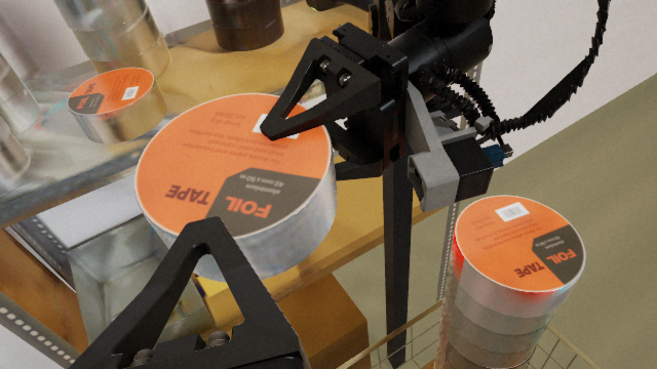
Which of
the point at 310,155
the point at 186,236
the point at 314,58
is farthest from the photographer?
the point at 314,58

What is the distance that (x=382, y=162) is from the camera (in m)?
0.335

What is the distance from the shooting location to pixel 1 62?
0.628 metres

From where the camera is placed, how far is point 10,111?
2.108 ft

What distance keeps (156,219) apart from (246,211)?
0.053m

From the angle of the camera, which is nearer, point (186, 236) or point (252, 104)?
point (186, 236)

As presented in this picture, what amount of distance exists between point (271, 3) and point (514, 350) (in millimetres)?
654

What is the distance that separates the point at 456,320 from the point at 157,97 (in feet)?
1.711

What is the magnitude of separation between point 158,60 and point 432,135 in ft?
1.992

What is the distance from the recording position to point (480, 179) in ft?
0.869

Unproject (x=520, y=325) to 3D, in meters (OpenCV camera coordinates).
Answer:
(0.209, 0.153, 0.460)

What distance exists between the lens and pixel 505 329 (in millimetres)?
470

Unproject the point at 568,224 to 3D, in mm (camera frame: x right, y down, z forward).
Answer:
(256, 43, 452)

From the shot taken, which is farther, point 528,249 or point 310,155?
point 528,249

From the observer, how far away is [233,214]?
0.798ft

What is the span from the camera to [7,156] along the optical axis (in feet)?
1.835

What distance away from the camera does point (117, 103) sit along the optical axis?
59.6 centimetres
